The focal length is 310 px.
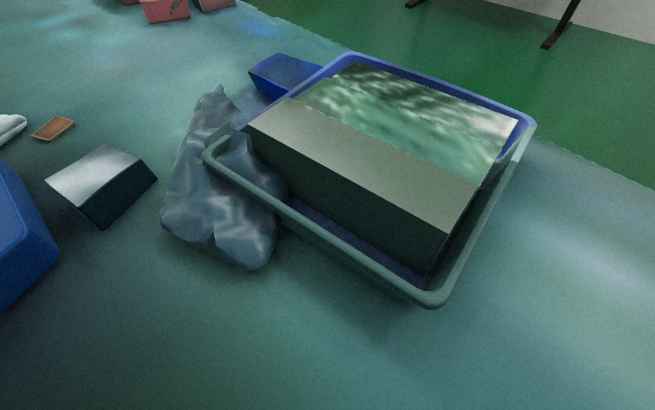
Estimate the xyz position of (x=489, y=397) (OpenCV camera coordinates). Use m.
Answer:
(0.187, 0.222, 0.355)

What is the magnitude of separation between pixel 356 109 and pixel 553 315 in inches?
16.38

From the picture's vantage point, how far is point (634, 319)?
0.41 m

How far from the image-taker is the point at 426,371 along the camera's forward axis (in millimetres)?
371

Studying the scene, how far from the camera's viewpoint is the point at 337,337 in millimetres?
395

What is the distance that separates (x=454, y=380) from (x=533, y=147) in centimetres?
50.1

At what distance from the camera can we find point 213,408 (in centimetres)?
34.6

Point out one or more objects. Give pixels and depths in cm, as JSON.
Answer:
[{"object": "box", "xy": [123, 178], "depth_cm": 49.4}, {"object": "small brown block", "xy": [57, 125], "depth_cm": 64.7}]

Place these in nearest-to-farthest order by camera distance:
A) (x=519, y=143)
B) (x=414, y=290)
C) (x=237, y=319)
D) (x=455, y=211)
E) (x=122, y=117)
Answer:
1. (x=414, y=290)
2. (x=455, y=211)
3. (x=237, y=319)
4. (x=519, y=143)
5. (x=122, y=117)

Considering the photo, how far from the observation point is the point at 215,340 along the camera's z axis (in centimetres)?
39.1

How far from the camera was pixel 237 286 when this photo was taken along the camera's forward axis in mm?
437

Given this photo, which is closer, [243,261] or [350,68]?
[243,261]

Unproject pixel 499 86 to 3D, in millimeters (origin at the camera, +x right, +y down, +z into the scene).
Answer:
(1202, -826, 2149)

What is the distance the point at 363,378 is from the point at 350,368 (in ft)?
0.06

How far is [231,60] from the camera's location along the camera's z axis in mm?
847

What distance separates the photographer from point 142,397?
35.2cm

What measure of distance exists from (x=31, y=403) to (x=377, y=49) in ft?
8.88
